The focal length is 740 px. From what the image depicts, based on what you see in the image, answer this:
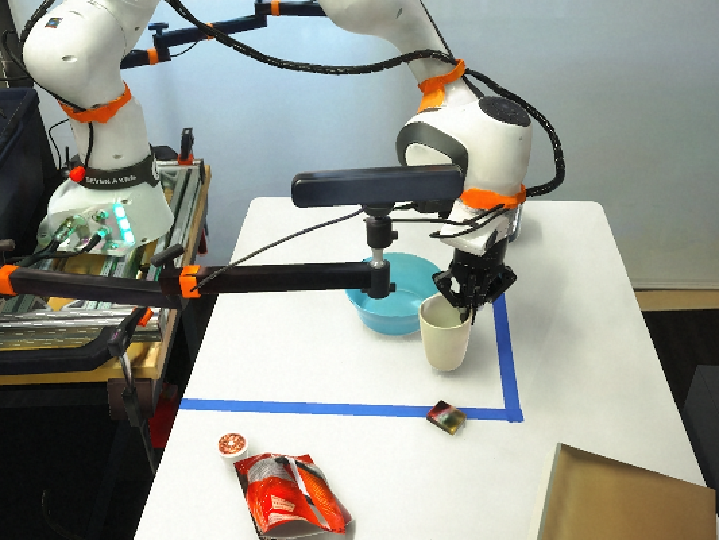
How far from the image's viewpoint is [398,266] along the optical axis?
1337 millimetres

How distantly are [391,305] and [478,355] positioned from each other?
0.618 ft

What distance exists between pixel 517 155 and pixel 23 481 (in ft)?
4.531

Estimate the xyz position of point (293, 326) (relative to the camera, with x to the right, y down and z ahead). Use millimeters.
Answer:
(-114, 97, 1282)

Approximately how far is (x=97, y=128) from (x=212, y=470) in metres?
0.536

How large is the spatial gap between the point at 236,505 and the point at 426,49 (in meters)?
0.667

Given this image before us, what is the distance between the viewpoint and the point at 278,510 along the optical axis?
90.1 cm

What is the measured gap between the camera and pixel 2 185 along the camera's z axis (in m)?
1.230

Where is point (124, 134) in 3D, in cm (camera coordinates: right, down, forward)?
(-36.3, -20.9, 115.2)

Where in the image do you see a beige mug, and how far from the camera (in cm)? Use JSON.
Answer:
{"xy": [443, 334], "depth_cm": 109.6}

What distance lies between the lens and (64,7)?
103.6 cm

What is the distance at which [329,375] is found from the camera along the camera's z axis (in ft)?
3.878

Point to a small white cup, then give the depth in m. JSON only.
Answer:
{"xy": [229, 442], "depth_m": 1.020}

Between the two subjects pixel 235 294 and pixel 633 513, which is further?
pixel 235 294

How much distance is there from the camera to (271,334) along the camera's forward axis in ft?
4.155

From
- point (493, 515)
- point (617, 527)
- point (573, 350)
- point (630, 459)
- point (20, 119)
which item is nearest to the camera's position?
point (617, 527)

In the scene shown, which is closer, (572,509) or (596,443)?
(572,509)

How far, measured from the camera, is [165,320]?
1.156m

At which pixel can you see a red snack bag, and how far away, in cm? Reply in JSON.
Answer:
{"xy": [275, 485], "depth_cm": 92.6}

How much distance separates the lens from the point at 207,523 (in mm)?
972
